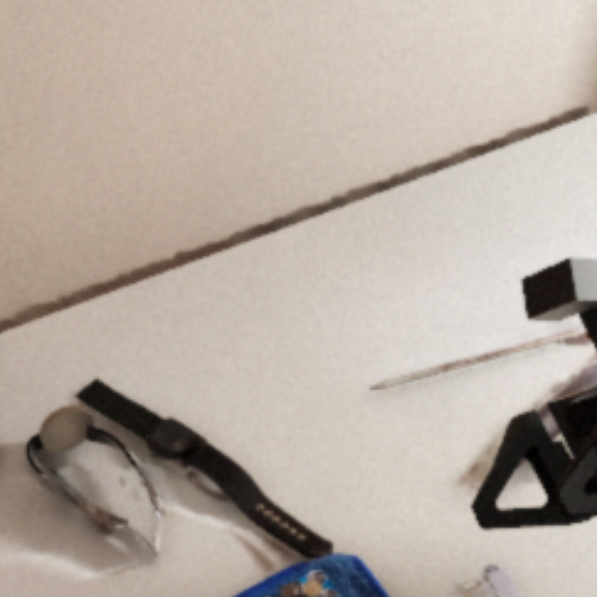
| distance camera to the black watch strap at x=255, y=502 | 96.4 cm |
| range to point x=247, y=94 | 114.6 cm |
| nearer item, point x=8, y=30 vs point x=373, y=171 | point x=8, y=30 |
| point x=408, y=53 depth estimate | 121.6 cm |
| front-most of point x=45, y=420, point x=16, y=297 | point x=45, y=420 |
| true distance point x=408, y=53 to the black watch strap at x=255, y=502 | 43.6 cm |
